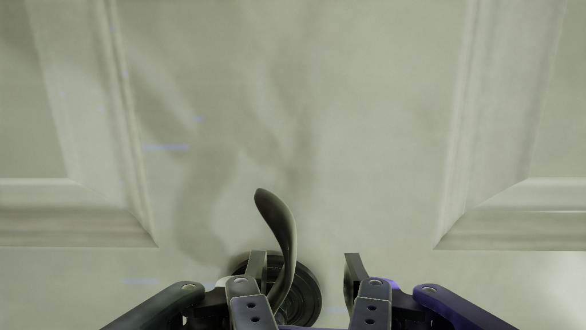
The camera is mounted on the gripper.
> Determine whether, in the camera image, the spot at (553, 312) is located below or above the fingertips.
below
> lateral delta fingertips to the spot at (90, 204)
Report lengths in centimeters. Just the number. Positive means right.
-13.5
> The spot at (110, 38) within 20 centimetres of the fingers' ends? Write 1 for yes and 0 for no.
1
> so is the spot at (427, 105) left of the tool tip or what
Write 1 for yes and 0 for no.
0
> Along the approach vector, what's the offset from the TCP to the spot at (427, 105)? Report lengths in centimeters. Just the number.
2.6
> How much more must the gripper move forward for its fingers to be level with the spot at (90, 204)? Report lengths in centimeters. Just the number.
6.2
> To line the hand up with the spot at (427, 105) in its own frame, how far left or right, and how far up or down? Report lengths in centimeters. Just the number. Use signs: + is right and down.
[6.6, -8.1]
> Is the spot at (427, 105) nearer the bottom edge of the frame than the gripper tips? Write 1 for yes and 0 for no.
0
